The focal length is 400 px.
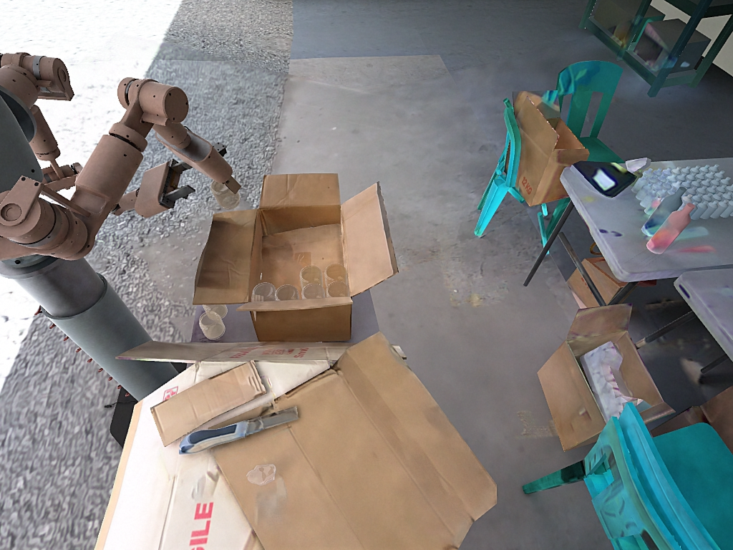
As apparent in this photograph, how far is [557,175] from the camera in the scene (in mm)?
1930

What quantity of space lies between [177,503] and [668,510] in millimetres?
1008

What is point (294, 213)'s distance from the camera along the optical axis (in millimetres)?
1253

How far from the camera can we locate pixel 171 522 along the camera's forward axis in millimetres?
692

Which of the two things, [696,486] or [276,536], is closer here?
[276,536]

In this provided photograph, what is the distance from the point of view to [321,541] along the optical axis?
67.6cm

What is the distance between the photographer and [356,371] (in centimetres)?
82.1

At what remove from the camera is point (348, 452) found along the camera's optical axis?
2.458ft

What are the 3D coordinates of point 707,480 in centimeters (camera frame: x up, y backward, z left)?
(-60.6, -118.1, -100.4)

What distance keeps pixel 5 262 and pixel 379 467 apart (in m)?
1.008

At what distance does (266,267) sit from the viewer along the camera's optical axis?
1175 mm

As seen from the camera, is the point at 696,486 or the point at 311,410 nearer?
the point at 311,410

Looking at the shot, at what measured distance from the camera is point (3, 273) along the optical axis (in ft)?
3.172

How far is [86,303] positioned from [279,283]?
1.797 feet

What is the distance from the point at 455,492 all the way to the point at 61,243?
2.528 feet

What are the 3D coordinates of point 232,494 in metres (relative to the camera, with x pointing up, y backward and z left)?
(-0.391, -0.715, 0.238)

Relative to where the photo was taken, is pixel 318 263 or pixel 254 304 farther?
pixel 318 263
